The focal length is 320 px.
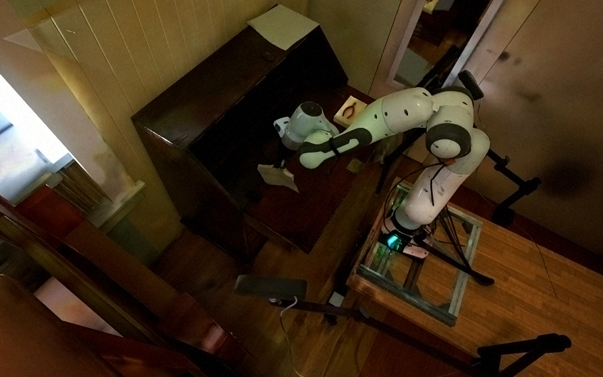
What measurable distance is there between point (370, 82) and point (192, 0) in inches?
54.73

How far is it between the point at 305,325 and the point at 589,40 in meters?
2.026

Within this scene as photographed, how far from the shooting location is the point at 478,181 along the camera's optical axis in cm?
241.6

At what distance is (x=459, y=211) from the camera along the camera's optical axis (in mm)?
1486

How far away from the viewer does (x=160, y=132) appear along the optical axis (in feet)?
3.977

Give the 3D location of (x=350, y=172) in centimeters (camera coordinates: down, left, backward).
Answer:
(-7.7, -23.1, -152.6)

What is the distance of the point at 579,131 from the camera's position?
1.781 metres

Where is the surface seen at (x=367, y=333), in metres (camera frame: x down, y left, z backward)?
(0.865, -0.397, -1.923)

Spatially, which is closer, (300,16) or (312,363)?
(300,16)

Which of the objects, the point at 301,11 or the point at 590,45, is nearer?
the point at 590,45

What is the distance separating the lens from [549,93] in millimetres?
1724

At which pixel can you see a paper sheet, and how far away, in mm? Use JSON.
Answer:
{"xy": [290, 30], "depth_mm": 1601}

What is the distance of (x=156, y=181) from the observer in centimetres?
162.9

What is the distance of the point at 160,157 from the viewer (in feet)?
4.510

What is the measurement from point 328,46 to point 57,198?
4.786 ft

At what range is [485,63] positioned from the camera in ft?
5.856

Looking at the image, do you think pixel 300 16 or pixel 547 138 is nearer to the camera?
pixel 300 16

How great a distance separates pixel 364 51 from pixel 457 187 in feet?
4.811
